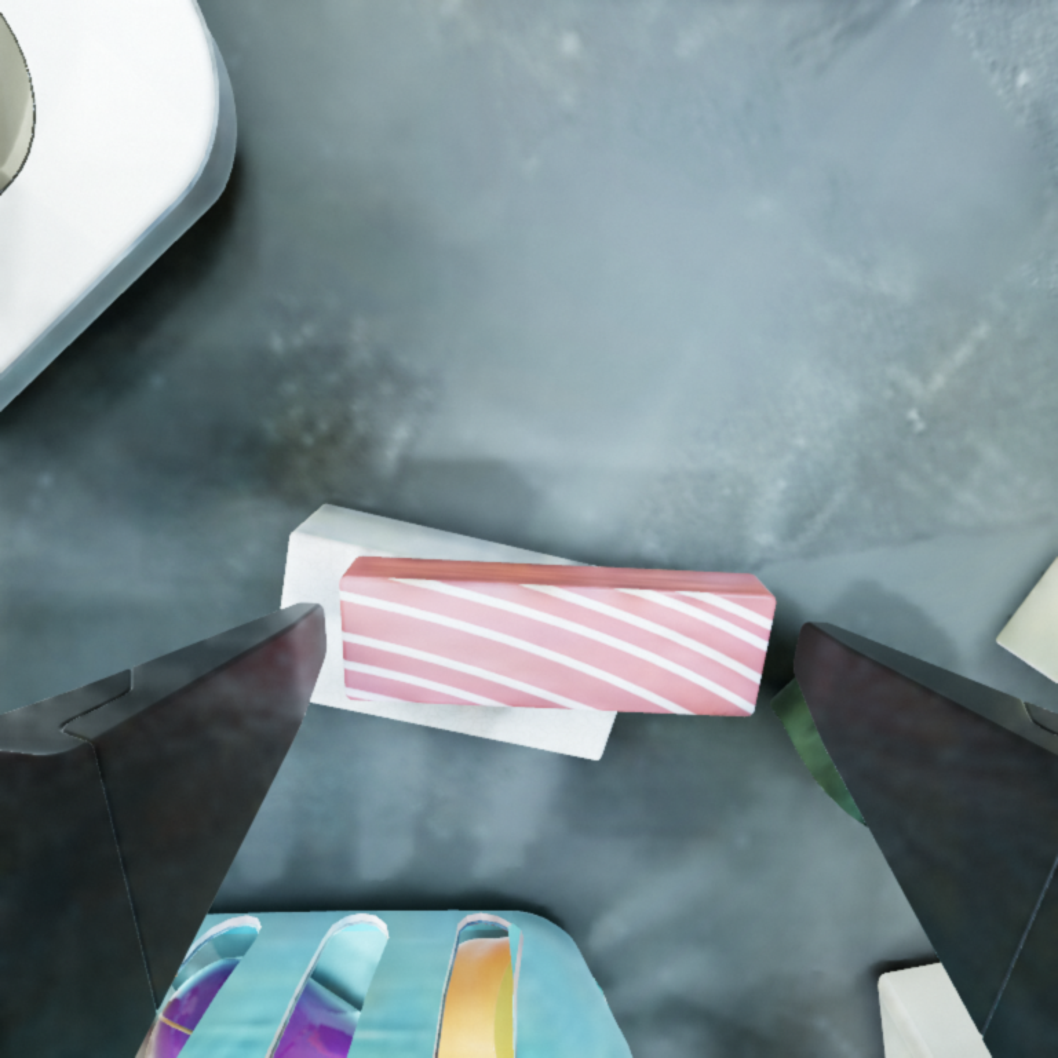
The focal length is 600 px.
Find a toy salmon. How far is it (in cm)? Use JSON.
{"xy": [661, 663], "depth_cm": 10.7}
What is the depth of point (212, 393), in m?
0.123
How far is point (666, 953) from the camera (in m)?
0.175
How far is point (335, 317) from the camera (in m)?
0.118
